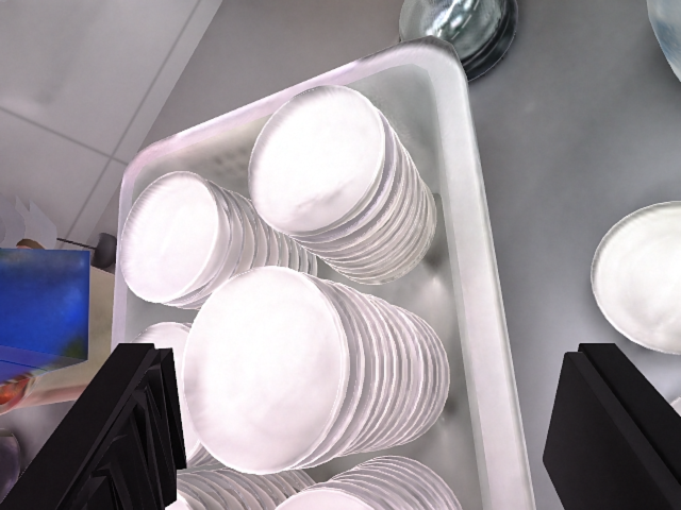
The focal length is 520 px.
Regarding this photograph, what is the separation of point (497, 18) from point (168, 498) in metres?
0.334

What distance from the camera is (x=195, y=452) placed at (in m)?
0.243

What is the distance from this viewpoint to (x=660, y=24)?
0.231 metres

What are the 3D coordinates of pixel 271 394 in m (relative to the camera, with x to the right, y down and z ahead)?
(-0.028, 0.056, 0.210)

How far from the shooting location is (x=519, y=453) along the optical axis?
198 millimetres

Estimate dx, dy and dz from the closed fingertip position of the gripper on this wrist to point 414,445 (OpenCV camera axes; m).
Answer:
(0.040, 0.086, 0.214)

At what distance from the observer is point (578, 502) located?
0.090 metres

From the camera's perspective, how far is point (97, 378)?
86 millimetres

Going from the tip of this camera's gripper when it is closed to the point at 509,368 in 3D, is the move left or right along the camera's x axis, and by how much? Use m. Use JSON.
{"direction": "right", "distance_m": 0.062}

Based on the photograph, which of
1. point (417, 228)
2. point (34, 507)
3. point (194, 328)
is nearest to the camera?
point (34, 507)

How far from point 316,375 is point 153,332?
0.382 feet

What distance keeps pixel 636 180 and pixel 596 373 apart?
24.4cm

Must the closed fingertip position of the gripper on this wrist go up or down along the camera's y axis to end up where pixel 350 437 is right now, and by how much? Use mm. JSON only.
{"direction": "down", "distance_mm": 36}

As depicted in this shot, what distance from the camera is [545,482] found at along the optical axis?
28.0 cm

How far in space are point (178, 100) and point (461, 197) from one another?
1.196ft

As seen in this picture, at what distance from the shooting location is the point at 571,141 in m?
0.313

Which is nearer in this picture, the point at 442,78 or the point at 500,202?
the point at 442,78

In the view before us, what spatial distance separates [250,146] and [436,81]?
0.126m

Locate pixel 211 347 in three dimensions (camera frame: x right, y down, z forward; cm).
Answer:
(-5.3, 3.8, 21.3)

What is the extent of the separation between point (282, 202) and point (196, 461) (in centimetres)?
13.3

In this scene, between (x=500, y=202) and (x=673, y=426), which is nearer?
(x=673, y=426)

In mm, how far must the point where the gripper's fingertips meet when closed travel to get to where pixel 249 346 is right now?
124

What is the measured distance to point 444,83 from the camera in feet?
0.814

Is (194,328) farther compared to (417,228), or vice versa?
(417,228)

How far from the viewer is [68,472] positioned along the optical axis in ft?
0.224

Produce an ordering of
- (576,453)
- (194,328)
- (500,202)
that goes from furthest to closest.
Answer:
(500,202)
(194,328)
(576,453)

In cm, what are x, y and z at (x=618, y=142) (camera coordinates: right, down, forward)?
(16.0, -6.5, 30.0)
